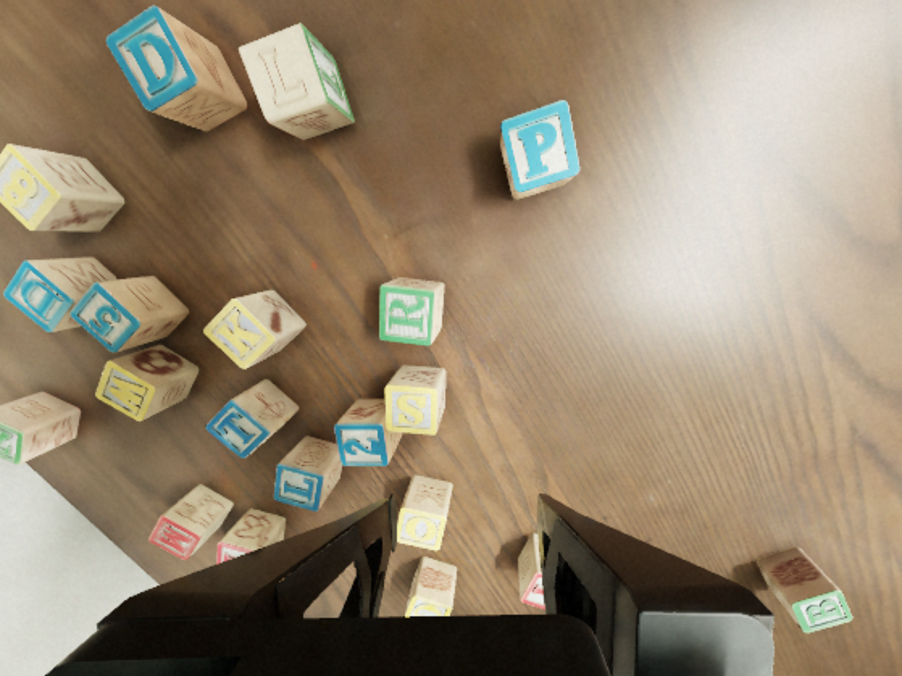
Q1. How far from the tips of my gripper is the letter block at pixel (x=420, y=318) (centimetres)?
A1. 9.2

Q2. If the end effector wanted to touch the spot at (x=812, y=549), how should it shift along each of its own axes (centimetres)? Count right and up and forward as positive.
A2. (24.3, -9.8, 10.0)

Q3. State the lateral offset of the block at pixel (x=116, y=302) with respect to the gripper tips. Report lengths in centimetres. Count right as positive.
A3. -19.1

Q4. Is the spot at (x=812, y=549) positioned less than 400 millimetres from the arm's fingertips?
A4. Yes.

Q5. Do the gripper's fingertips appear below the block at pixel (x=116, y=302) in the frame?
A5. Yes.

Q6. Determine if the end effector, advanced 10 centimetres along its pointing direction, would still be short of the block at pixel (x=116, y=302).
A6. No.

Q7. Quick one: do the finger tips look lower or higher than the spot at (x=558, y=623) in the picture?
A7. Higher.

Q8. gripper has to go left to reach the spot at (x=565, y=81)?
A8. No.

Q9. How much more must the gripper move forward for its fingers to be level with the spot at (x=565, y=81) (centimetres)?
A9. 5.8

